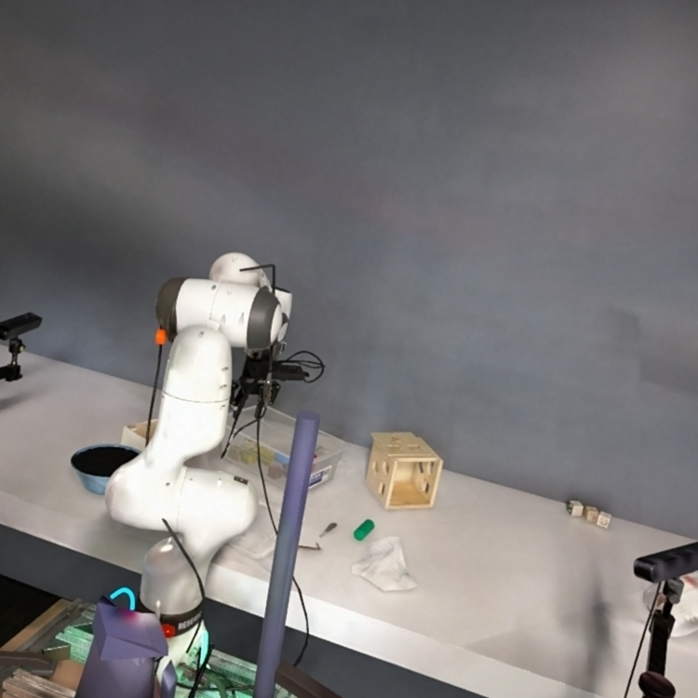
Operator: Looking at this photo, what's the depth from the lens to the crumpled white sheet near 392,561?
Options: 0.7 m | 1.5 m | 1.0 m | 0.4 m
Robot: 1.5 m
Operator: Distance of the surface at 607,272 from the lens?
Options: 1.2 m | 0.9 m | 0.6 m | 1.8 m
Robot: 1.8 m
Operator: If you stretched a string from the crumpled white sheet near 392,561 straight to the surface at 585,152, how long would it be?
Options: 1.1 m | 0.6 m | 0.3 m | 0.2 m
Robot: 1.1 m
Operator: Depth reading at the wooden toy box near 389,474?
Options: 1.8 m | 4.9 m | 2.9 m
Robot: 1.8 m
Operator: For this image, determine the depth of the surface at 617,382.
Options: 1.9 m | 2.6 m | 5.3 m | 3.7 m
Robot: 1.9 m
